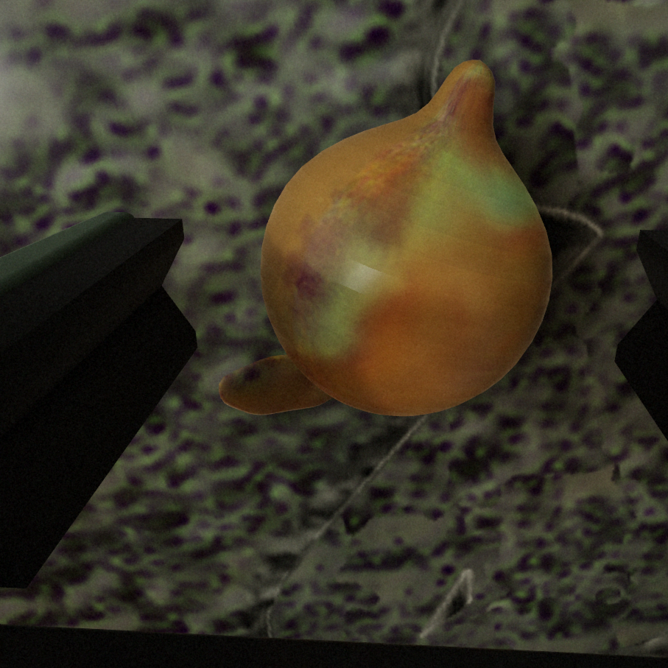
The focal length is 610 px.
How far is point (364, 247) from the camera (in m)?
0.09
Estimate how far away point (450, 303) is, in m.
0.09
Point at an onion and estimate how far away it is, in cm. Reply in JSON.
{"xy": [408, 310], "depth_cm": 8.5}
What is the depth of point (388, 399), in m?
0.10
